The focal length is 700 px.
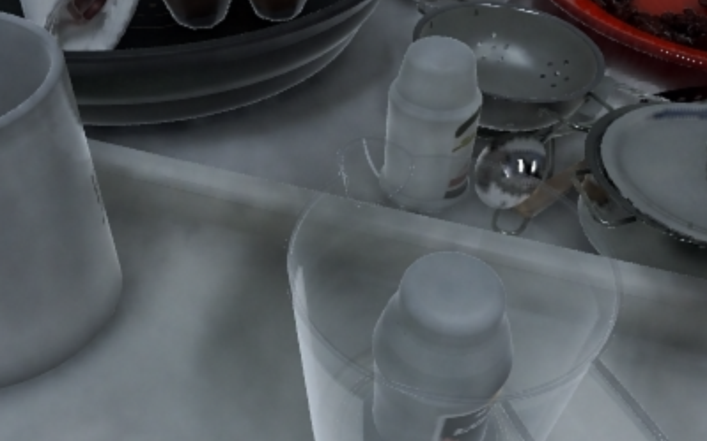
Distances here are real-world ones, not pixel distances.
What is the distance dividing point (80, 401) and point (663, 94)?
0.340m

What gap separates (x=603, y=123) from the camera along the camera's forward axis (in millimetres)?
308

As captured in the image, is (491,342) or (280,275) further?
(280,275)

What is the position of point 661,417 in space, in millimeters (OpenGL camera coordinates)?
(105, -67, -235)

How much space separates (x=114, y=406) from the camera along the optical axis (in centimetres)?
23.3

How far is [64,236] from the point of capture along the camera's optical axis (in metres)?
0.220

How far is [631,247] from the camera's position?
0.276 m

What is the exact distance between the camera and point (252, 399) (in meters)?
0.236

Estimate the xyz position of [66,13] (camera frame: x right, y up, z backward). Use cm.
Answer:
(-16.6, 12.1, -41.3)

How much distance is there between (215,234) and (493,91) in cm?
17.5

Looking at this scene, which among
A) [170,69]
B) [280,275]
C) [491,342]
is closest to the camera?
[491,342]

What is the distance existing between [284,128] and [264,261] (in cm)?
10.0

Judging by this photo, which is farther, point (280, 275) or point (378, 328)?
point (280, 275)

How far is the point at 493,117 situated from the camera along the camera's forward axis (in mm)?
327

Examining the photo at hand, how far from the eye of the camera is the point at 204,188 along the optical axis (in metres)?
0.279

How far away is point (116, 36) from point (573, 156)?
25.1cm

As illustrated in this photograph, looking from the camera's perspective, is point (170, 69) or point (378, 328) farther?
point (170, 69)

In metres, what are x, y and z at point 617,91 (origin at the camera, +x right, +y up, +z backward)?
(0.153, 0.075, -0.398)

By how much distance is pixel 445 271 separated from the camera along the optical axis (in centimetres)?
18.1

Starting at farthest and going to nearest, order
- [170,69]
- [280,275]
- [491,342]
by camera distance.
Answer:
[170,69] > [280,275] > [491,342]

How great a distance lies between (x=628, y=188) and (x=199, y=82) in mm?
191

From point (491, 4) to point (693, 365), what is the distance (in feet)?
0.724

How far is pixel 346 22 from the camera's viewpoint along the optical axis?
353 millimetres
